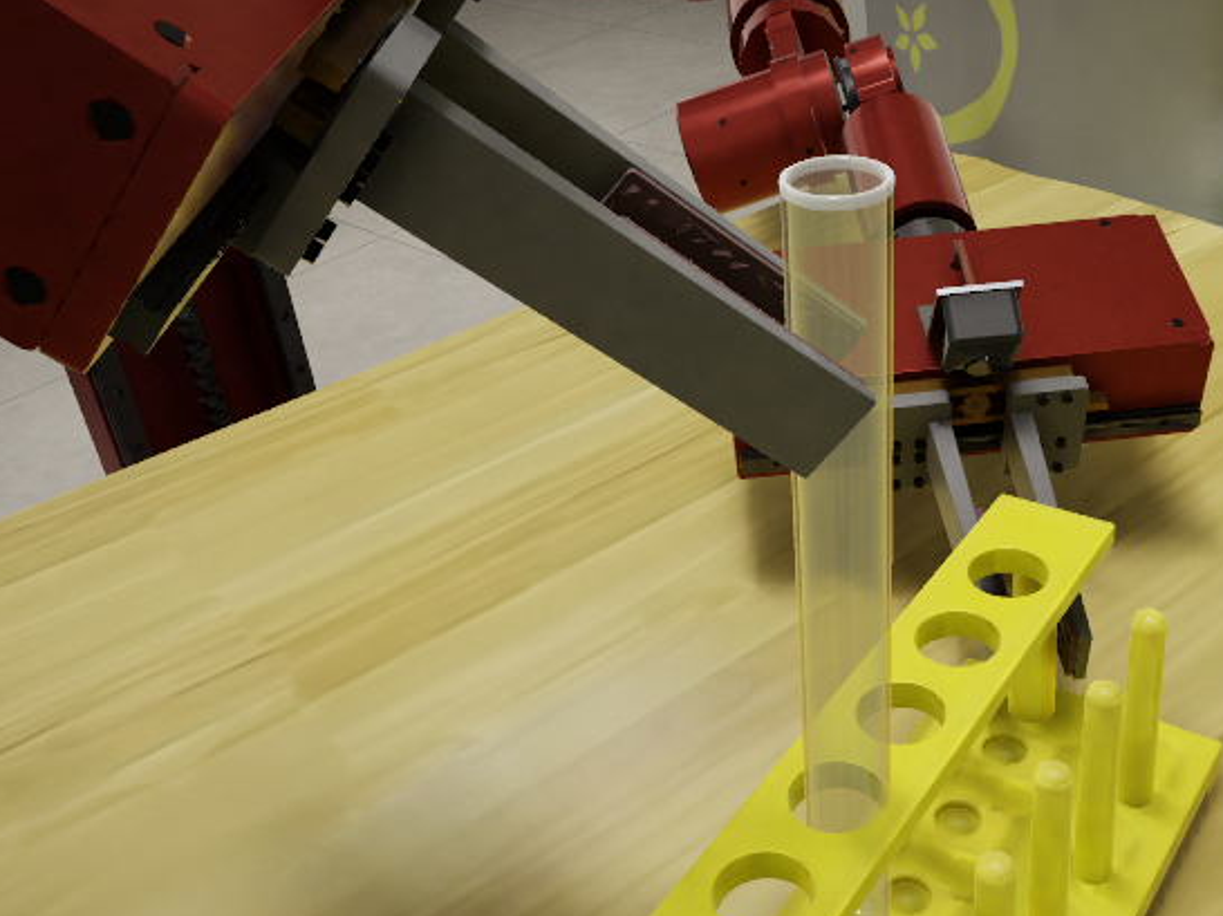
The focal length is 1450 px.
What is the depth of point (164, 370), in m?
0.938
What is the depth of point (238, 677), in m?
0.507
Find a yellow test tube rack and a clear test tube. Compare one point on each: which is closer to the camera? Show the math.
Yellow test tube rack: pixel (1033, 901), depth ~ 35.5 cm
Clear test tube: pixel (854, 552), depth ~ 28.2 cm
Compare the depths: 28.2 < 35.5
Answer: clear test tube
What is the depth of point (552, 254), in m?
0.239
